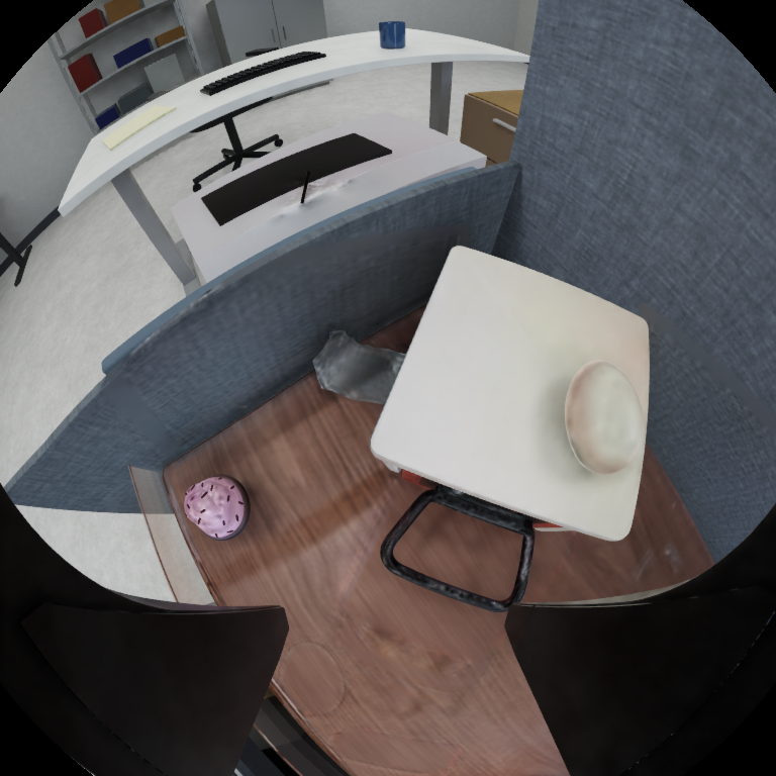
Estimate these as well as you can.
- Looking down from my wrist, is the black handle @ (459, 502) off to my left?
= no
- What's the left-right separation from the fingertips to the spot at pixel (724, 390) (metres)?
= right 0.242
- Estimate the left/right move needed to align the gripper with the pink cupcake. Answer in metres.
= left 0.113
- What's the horizontal offset of the spot at pixel (541, 590) from the tool tip in this view (metres)?
= right 0.114
